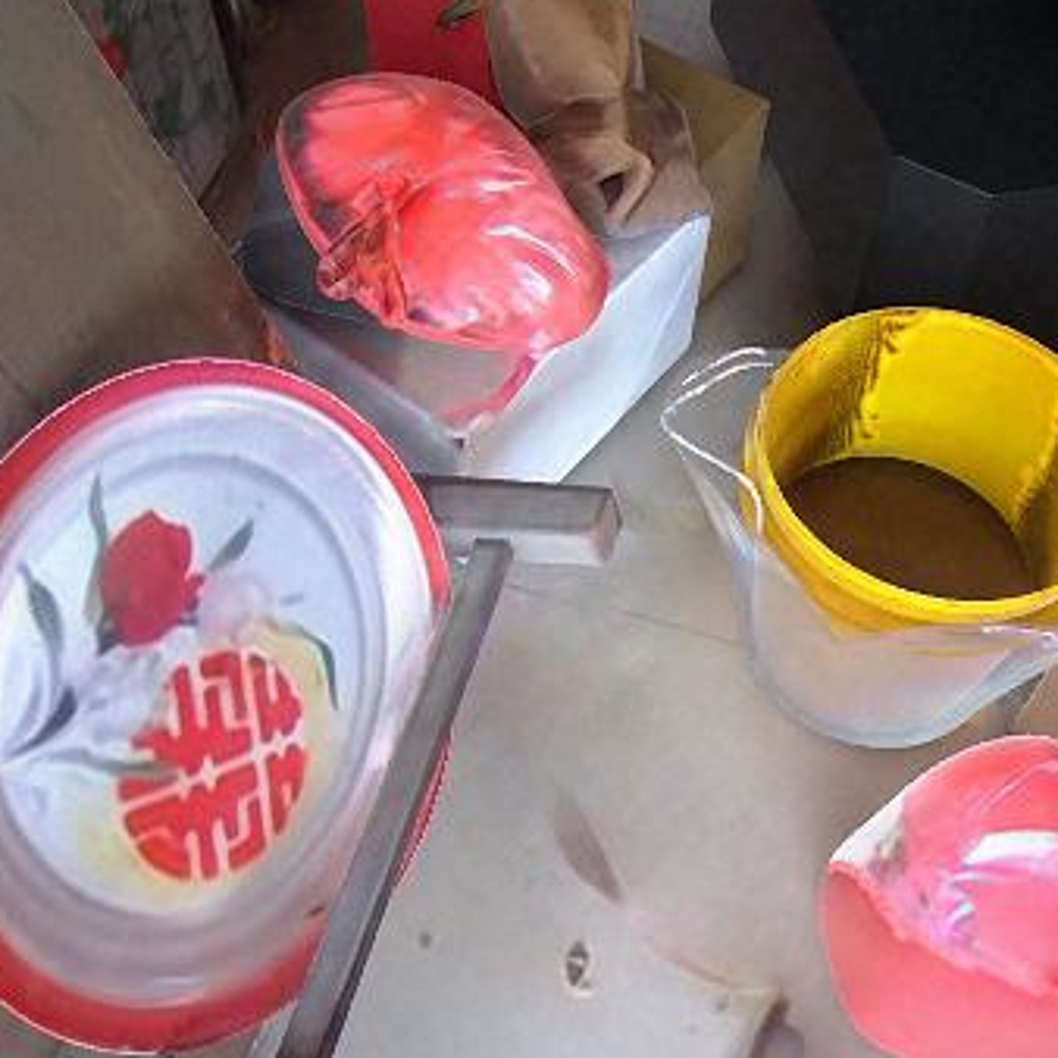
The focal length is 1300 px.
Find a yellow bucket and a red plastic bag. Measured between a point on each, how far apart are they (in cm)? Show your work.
Yellow bucket: pixel (849, 489), depth: about 107.8 cm
Red plastic bag: pixel (1009, 852), depth: about 74.6 cm
Offset across the image: about 22.9 cm
Depth offset = 107.8 - 74.6 = 33.2 cm
Total distance = sqrt(offset across the image^2 + depth offset^2) = sqrt(22.9^2 + 33.2^2) = 40.3 cm
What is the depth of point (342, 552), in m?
0.868
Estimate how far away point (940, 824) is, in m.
0.775
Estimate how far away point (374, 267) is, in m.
0.839
